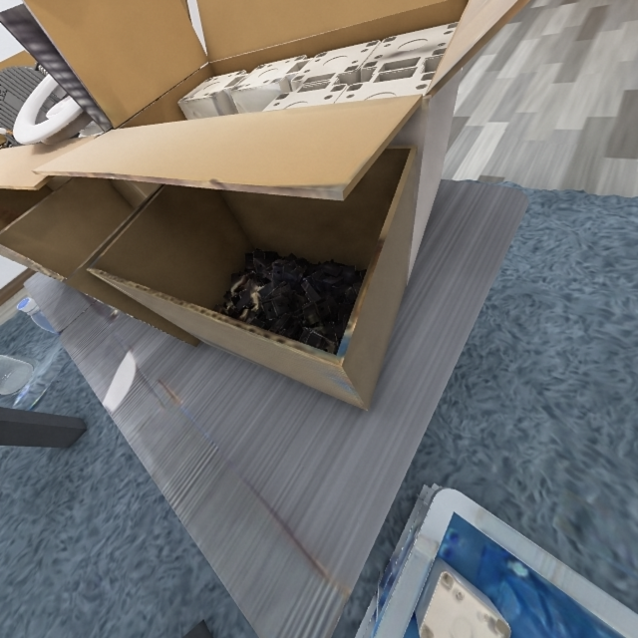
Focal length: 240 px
How far is the large cardboard box at (272,157) from where the picture was taken in cm?
9.4 cm
The white trim ring at (74,123) — depth in cm?
22.8 cm
Does the spot at (162,562) fall at a range of less than 20 cm from the camera?
no
Tell me how far it is between the large cardboard box at (272,157) and the white trim ring at (74,123). Use cm.
28.4 cm
What is the distance between the camera and the spot at (549,483) in cm?
29.5 cm
Of the spot at (530,462) and the spot at (136,355), which is a longer way from the camera?
the spot at (530,462)
Could you figure out which of the spot at (204,347) and the spot at (262,384) is farther away?
the spot at (204,347)
Based on this photo, what's the distance between the spot at (456,215) and the spot at (262,384) in cm?
25.0 cm
